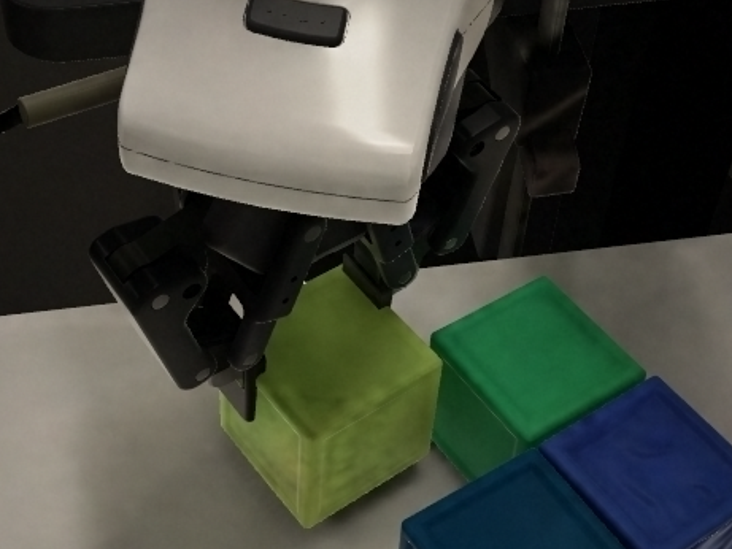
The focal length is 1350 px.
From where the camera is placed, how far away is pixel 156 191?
1459 millimetres

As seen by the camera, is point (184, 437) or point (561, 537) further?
point (184, 437)

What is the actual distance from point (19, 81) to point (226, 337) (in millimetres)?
1238

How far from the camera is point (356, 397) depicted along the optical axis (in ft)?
1.418

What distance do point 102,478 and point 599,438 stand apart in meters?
0.179

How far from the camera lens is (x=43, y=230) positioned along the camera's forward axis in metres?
1.412

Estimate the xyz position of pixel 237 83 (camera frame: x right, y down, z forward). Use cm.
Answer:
(-2.6, -3.8, 26.8)

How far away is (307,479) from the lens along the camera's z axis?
438mm

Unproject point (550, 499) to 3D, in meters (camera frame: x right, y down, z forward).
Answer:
(0.058, 0.071, 0.427)

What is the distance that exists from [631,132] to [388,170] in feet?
1.628

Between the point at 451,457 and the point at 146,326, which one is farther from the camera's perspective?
the point at 451,457

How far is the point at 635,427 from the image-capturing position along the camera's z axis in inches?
17.57

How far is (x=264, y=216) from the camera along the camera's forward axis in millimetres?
375

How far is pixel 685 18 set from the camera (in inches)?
26.90

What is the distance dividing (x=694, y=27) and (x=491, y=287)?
21.8cm

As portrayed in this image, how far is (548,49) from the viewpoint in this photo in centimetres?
54.0

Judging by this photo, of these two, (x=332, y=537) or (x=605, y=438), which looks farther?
(x=332, y=537)
